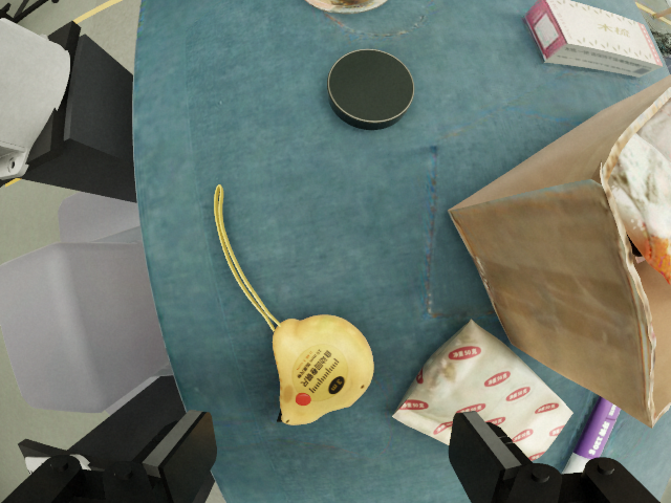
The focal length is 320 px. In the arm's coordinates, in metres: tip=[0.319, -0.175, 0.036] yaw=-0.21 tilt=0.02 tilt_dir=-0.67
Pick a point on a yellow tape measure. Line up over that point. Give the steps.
Yellow tape measure: pixel (336, 374)
Spot straight below the gripper: (331, 349)
Gap right in the picture ≈ 0.003 m
Gap up in the picture ≈ -0.017 m
Picture right, in the arm's axes = (cos(yaw), sin(yaw)) = (cos(-0.21), sin(-0.21)) = (0.978, -0.208)
Picture up, in the arm's axes = (-sin(yaw), cos(yaw)) = (0.208, 0.978)
Move = gap right * picture right + gap up * picture up = 0.003 * (0.978, -0.208) + (-0.017) * (0.208, 0.978) = (-0.001, -0.017) m
Target = tip + move = (0.319, -0.175) + (-0.001, -0.017) = (0.318, -0.192) m
Distance to move = sqrt((-0.001)^2 + (-0.017)^2) = 0.017 m
Lined up before moving (within 0.02 m)? 0.017 < 0.02, so yes
